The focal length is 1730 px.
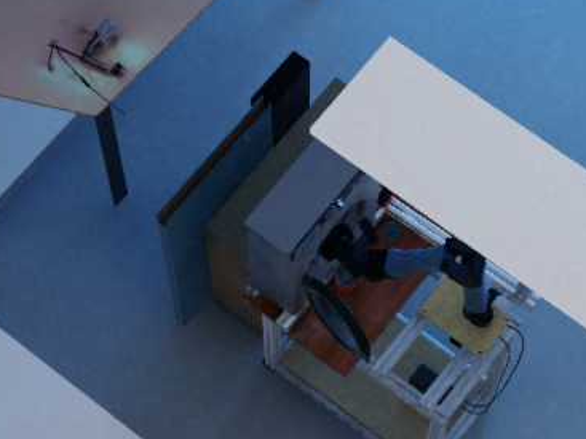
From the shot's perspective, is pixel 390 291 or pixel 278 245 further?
pixel 390 291

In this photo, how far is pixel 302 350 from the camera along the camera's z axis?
5359mm

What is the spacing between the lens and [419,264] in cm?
440.0

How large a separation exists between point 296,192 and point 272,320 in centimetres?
52.5

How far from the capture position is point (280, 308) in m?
4.771

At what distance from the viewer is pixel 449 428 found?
5260 mm

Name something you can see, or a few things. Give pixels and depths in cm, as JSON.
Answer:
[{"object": "round washing machine door", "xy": [334, 315], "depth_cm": 454.0}]

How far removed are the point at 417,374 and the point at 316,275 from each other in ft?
2.439

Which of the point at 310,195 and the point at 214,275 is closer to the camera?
the point at 310,195

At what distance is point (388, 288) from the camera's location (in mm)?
4794

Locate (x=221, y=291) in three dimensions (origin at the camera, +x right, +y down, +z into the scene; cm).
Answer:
(-22.6, 22.7, 544.7)

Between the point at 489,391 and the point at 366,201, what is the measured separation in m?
0.974

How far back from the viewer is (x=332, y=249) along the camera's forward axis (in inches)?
176.57

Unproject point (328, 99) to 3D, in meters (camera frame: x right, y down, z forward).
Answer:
(0.106, -0.360, 5.191)

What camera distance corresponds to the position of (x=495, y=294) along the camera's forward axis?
4761mm

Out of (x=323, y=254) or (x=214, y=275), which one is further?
(x=214, y=275)

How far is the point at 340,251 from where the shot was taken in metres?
4.472
